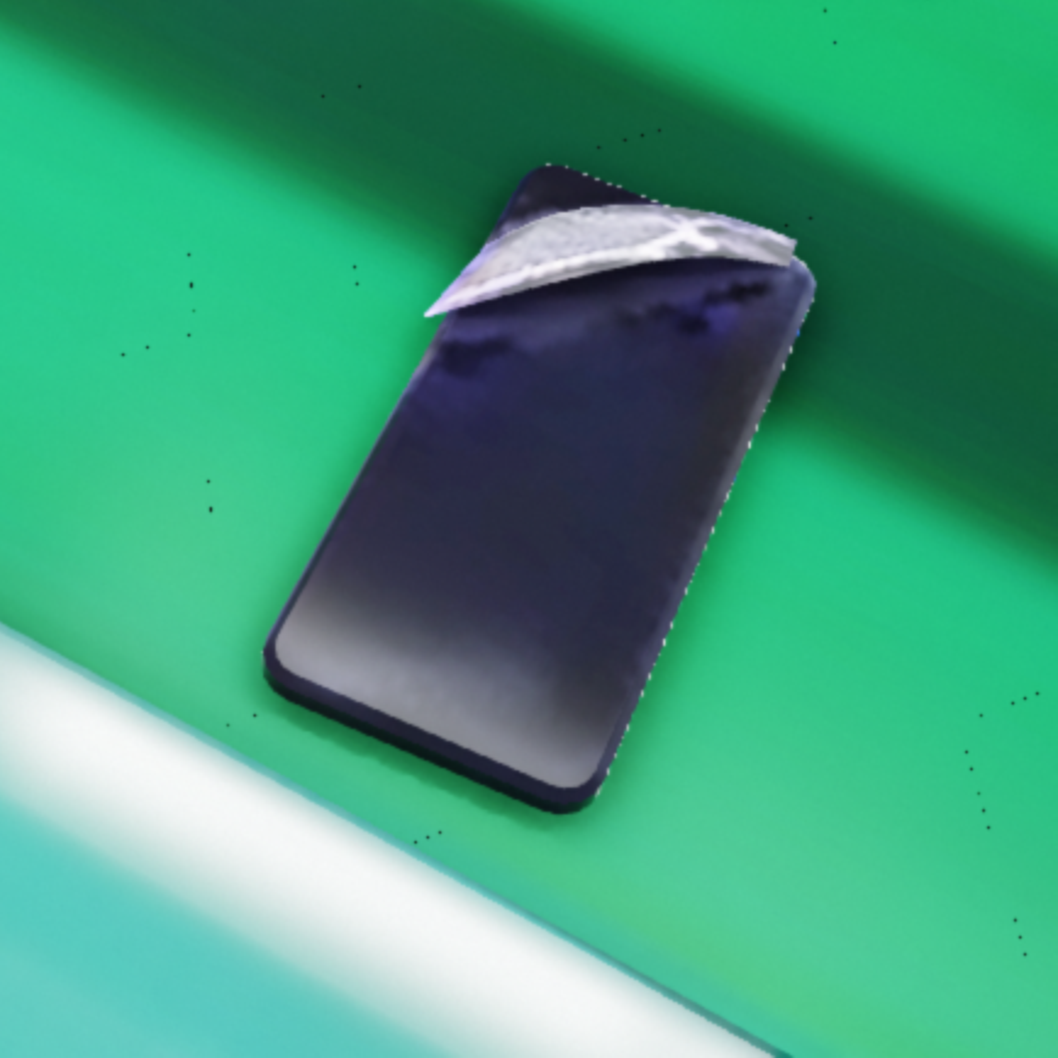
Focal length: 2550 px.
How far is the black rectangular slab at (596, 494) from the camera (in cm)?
60.2
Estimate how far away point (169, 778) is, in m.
0.532
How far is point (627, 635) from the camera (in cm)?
57.3
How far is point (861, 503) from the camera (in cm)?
61.7
